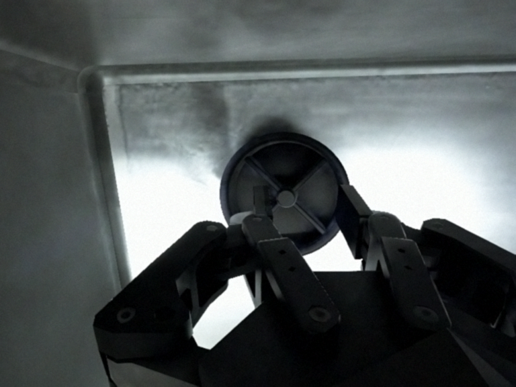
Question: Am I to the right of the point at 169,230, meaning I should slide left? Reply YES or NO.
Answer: YES.

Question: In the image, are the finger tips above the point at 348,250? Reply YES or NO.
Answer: YES.

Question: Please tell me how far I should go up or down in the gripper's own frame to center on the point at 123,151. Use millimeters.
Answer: Go 17 mm up.

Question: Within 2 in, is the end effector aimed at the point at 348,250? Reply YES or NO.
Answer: NO.

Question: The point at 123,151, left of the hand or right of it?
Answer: I'm going with left.

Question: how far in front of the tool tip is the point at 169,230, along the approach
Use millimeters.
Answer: 42 mm from the fingertips.

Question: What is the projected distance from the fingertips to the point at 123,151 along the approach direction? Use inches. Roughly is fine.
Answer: Roughly 2 in ahead of the tips.

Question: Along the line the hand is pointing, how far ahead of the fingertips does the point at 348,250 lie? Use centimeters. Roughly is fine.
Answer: About 4 cm, forward only.

